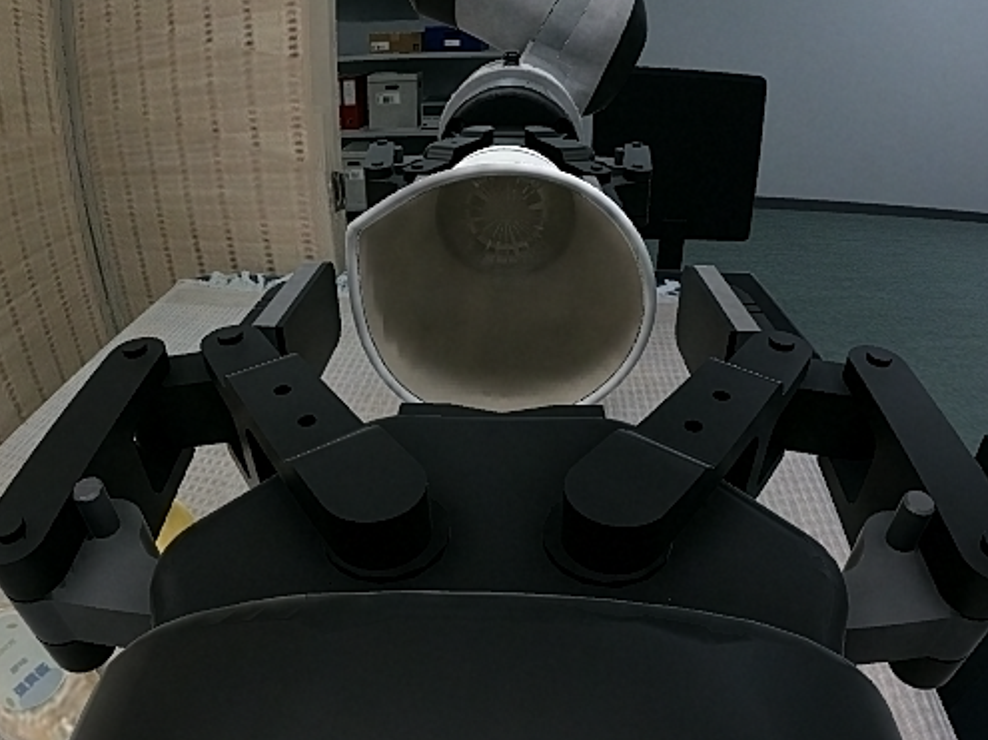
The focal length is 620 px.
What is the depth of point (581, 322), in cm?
18.6
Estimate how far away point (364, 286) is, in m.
0.15
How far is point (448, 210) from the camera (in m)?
0.23
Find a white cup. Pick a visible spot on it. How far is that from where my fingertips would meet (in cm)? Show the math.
Where the fingertips would meet: pixel (508, 289), depth ≈ 15.6 cm
White cup: pixel (537, 246), depth ≈ 23.0 cm
Forward = object depth - fingertip depth = 23.0 - 15.6 = 7.4 cm
Right of the fingertips ≈ 1.0 cm
Down from the fingertips ≈ -1.5 cm
Total distance = sqrt(forward^2 + right^2 + down^2) = sqrt(7.4^2 + 1.0^2 + (-1.5)^2) = 7.6 cm
